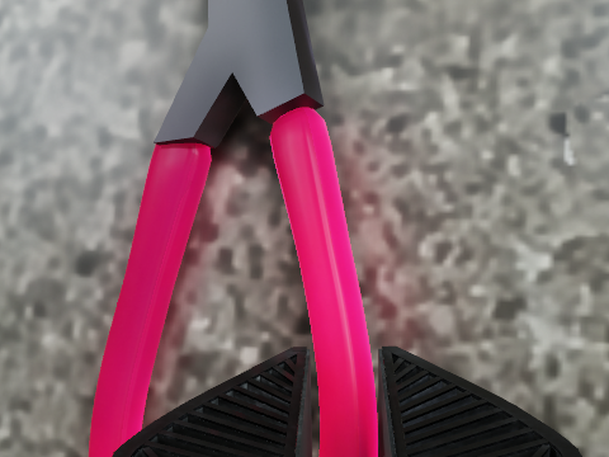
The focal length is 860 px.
[request] In this picture, how far from the camera is the pink handled long nose pliers seen at (269, 55), in millimeters? Leave out the unit.
[reply] 166
[request] Give the depth of the surface at (308, 88) relative to the camera. Measure in millimeters. Leave out the unit.
[reply] 163
[request] Estimate how far from the lens the surface at (360, 344) is. Measure in millimeters. Leave out the unit.
[reply] 151
[request] Judging by depth only, is the surface at (138, 380) nearer to the viewer than the surface at (362, 419)? Reply YES or NO.
[reply] NO.
[request] For the log: distance between the pink handled long nose pliers seen at (269, 55) and the surface at (308, 88), in millimeters? Leave out the unit.
[reply] 11
[request] Give the depth of the surface at (292, 428) relative to the camera. Measure in millimeters. Leave out the unit.
[reply] 123
[request] is the surface at (310, 259) closer than 110 mm to the camera
Reply YES or NO.
[reply] NO.
[request] depth from camera for the surface at (263, 377)
Measure in millimeters. Leave out the unit.
[reply] 141
